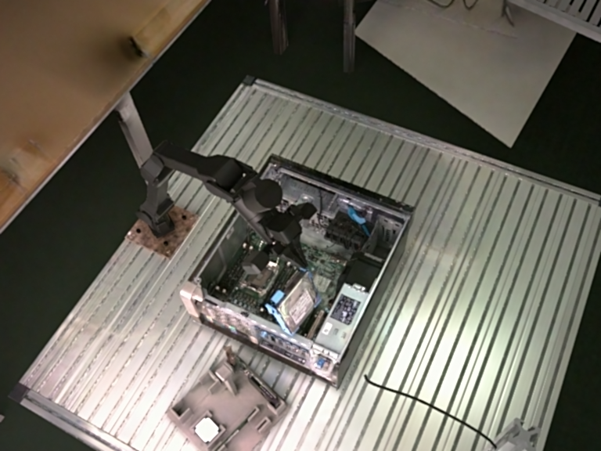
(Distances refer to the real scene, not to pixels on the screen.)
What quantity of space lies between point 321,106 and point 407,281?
0.67 meters

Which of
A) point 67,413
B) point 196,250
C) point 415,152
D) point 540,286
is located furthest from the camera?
point 415,152

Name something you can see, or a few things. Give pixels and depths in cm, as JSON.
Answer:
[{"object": "silver hard drive", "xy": [294, 306], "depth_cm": 127.8}, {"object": "silver cpu chip", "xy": [207, 434], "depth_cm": 140.0}]

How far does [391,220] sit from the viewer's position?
59.77 inches

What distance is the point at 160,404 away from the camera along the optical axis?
1.47 metres

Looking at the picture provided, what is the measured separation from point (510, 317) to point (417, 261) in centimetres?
27.5

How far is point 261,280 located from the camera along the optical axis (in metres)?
1.60

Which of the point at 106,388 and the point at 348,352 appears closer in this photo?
the point at 348,352

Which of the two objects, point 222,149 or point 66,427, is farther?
point 222,149

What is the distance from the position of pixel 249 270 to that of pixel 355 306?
316 mm

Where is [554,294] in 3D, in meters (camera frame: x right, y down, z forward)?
(0.658, 0.179, 1.565)

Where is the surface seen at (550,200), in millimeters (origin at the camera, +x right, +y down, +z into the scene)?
(711, -72, 1717)

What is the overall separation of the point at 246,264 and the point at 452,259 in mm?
682

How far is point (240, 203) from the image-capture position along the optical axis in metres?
1.18

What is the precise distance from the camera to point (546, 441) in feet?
7.10

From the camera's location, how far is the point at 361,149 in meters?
1.84

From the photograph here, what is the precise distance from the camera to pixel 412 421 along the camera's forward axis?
4.645 feet

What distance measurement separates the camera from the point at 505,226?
167.9cm
